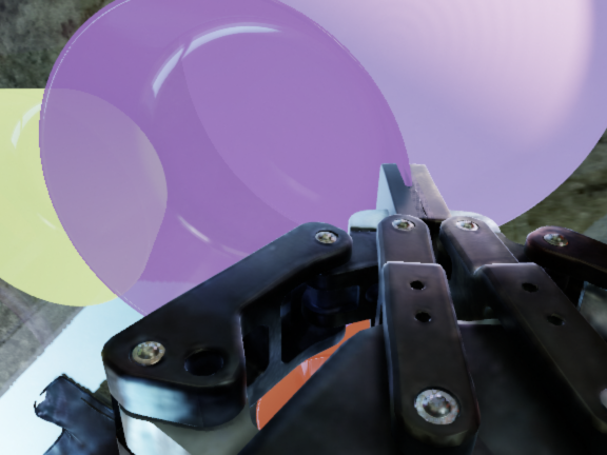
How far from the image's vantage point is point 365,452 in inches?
2.91

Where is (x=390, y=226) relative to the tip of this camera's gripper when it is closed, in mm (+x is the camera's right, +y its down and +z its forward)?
(-10, 10, -47)

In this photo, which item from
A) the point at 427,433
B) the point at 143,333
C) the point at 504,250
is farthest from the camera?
the point at 504,250

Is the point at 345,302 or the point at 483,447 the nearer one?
the point at 483,447

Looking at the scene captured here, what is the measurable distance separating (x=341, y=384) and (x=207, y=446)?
22mm

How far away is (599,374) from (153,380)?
0.215 ft

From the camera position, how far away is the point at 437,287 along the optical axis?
97 millimetres

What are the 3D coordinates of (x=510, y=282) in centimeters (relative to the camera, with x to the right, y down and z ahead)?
(3.7, 1.0, 9.8)

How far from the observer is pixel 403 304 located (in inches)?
3.62

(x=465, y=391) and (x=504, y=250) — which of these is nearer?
(x=465, y=391)

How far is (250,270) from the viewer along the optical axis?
108mm

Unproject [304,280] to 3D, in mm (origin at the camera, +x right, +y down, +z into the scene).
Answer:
(0, 11, 111)

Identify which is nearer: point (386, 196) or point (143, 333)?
point (143, 333)

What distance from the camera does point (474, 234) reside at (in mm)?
122

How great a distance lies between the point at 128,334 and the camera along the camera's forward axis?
9.0 cm

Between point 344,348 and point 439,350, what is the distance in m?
0.018

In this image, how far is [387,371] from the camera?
8.7 cm

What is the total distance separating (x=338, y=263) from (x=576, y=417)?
5.5 cm

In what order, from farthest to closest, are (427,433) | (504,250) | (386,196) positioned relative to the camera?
(386,196) → (504,250) → (427,433)

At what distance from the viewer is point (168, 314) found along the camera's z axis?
9.5cm

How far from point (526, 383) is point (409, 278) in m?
0.026

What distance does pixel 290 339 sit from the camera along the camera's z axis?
0.124 m

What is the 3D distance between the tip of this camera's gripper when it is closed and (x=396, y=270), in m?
0.073

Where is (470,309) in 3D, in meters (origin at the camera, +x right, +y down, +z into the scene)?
(0.034, 0.016, 0.110)
